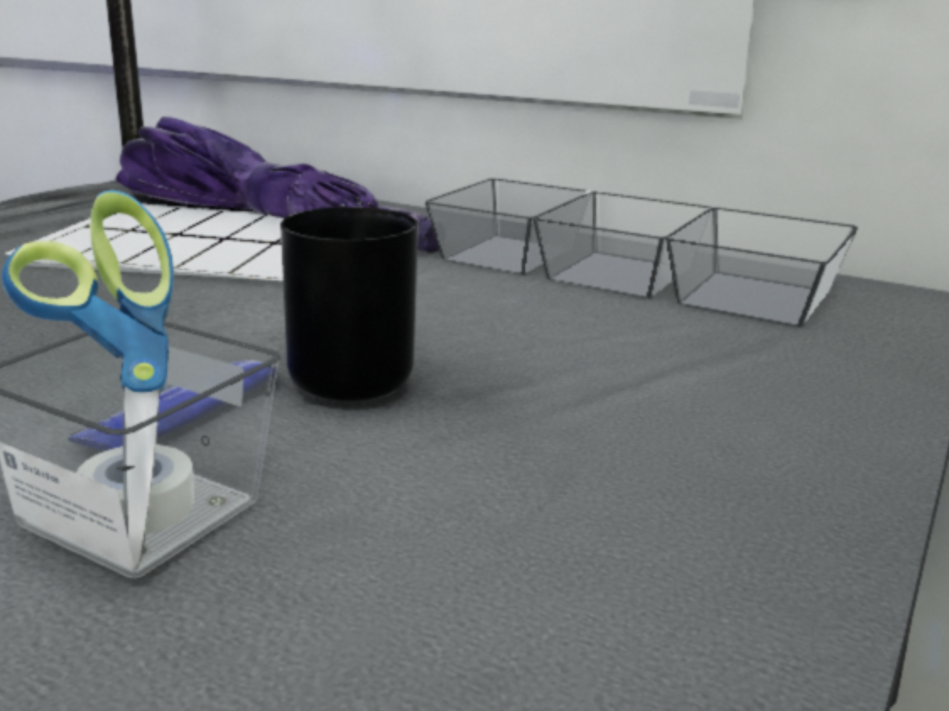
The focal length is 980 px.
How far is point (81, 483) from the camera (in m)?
0.400
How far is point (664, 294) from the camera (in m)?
0.789
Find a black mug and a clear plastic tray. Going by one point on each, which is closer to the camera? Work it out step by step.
Black mug: at (367, 299), depth ≈ 55.5 cm
Clear plastic tray: at (524, 235), depth ≈ 81.2 cm
Comparison: 55.5 < 81.2
Answer: black mug
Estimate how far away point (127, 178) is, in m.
1.065
